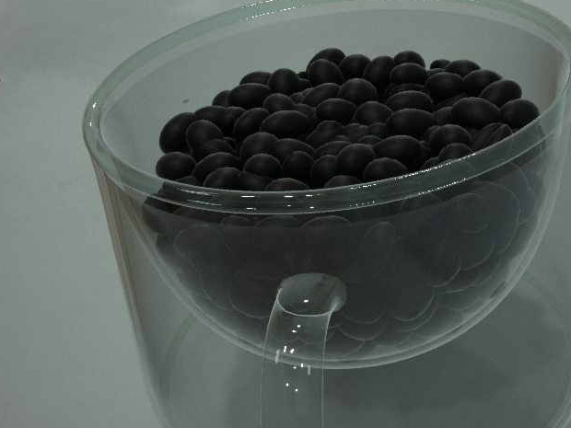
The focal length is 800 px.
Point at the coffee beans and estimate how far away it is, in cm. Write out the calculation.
Position in the image: (390, 70)
Edge pixels: (363, 76), (425, 66)
Span in pixels = sqrt((425 - 363)^2 + (76 - 66)^2) = 63 px
Real span ≈ 1.4 cm
Depth = focal length * real span / span in pixels = 800 * 1.4 / 63 = 17.8 cm
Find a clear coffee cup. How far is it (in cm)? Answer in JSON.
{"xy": [410, 323], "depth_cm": 12.2}
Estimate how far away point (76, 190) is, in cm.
27.4
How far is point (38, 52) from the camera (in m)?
0.39
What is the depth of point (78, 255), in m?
0.24
